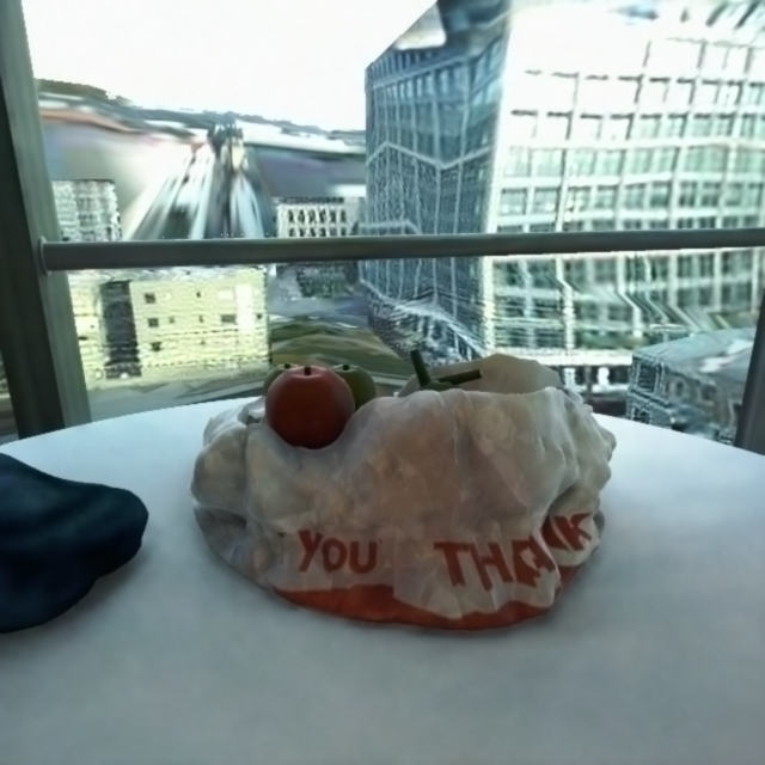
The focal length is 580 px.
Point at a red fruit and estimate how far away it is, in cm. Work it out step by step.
Pixel: (316, 391)
Edges: (271, 384), (344, 428)
Apparent size = √((344 - 271)² + (428 - 384)²) = 85 px
Actual size ≈ 6.2 cm
Depth = focal length · actual size / apparent size = 580 · 6.2 / 85 = 42.3 cm
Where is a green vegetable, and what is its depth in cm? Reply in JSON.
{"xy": [424, 381], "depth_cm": 47.0}
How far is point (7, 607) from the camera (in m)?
0.332
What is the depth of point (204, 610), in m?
0.364
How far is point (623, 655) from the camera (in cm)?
33.0
